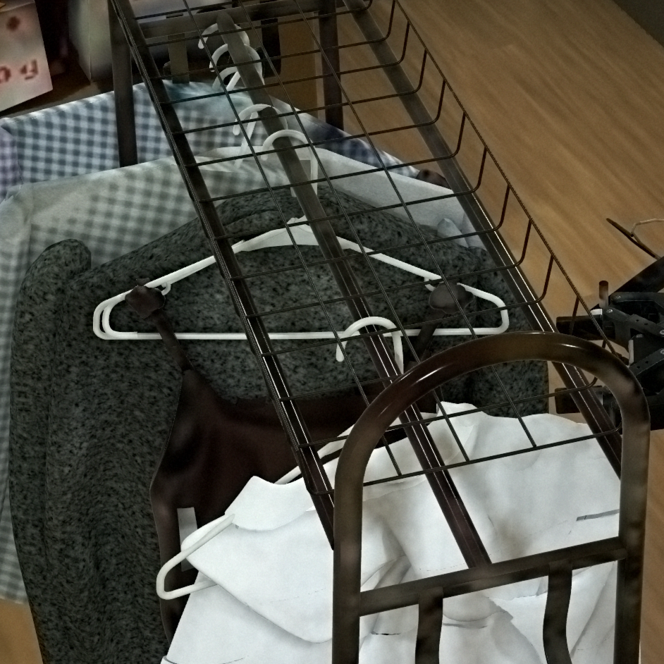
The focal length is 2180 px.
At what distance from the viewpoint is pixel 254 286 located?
2109 millimetres

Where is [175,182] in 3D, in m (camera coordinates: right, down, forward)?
(-0.155, -0.148, 2.156)

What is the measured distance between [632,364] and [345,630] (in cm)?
36.7

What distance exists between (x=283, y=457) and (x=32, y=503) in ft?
0.930

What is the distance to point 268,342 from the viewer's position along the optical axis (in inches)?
65.05

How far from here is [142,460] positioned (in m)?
2.244

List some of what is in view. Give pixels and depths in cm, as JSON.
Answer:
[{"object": "clothes rack", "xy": [609, 367], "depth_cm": 144.4}]

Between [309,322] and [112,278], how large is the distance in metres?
0.196

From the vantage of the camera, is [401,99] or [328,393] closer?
[401,99]

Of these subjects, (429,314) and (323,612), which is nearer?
(323,612)

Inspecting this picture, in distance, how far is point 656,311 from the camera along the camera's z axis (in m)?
1.811

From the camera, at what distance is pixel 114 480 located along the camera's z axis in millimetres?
2279

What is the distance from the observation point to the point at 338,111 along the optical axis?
2.269 metres

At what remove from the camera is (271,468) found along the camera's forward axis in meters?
2.210

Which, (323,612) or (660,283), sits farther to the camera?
(660,283)

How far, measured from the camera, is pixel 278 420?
2184mm

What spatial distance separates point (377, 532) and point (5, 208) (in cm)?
54.5

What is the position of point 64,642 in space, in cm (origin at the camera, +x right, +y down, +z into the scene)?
(-29.1, 33.7, 237.2)
